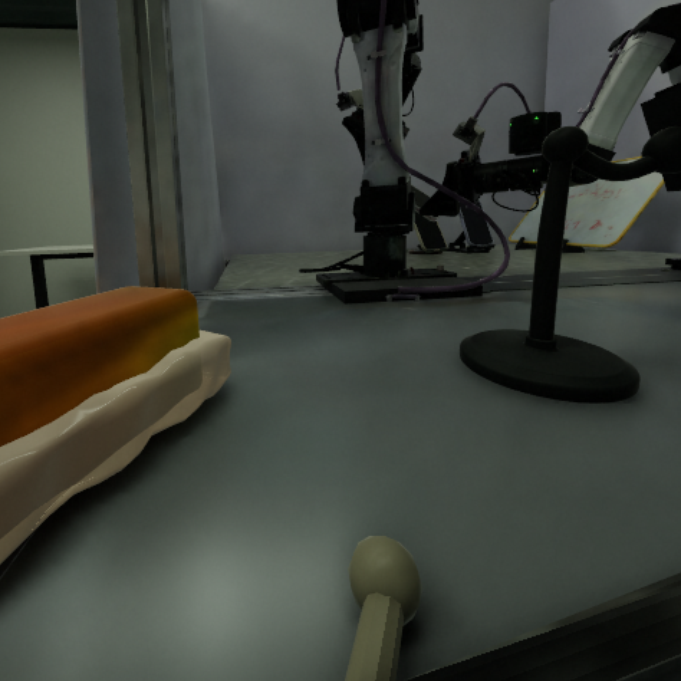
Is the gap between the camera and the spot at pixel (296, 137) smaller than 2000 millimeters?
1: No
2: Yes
2: Yes

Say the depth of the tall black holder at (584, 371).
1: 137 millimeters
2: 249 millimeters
2: 249 millimeters

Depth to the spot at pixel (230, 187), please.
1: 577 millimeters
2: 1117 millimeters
2: 1117 millimeters

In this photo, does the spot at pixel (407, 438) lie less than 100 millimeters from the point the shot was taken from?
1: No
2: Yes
1: No

